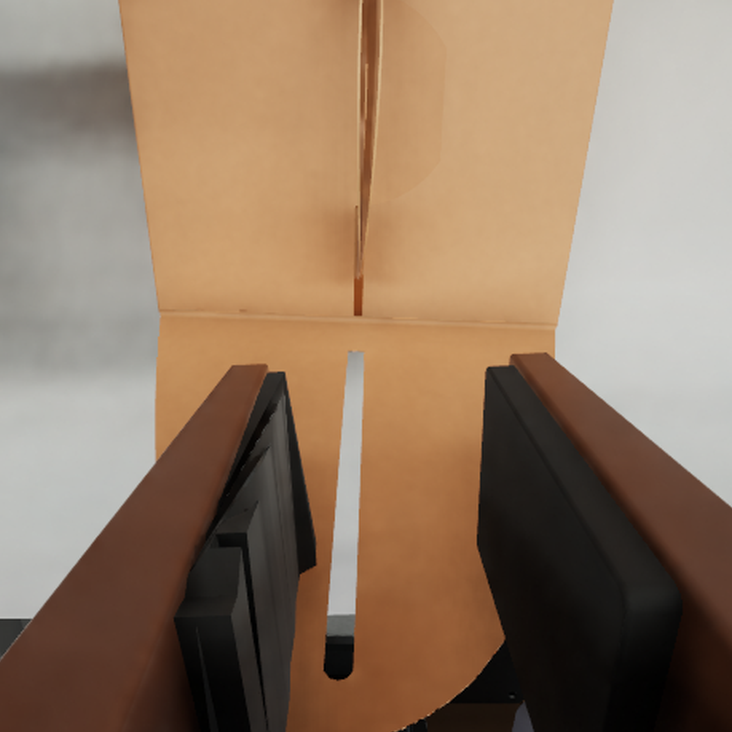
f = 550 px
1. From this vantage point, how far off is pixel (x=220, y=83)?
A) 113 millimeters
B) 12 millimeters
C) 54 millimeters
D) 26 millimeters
A) 113 millimeters
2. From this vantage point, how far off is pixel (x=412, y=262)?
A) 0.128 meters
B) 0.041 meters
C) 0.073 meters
A) 0.128 meters
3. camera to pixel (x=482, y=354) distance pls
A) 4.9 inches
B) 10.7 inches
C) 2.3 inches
A) 4.9 inches
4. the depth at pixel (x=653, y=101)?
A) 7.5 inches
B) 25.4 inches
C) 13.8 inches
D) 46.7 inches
A) 7.5 inches
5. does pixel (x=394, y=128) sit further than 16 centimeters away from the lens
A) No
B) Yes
A) No
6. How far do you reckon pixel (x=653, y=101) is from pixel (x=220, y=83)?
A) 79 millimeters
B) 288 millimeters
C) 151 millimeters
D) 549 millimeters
C) 151 millimeters
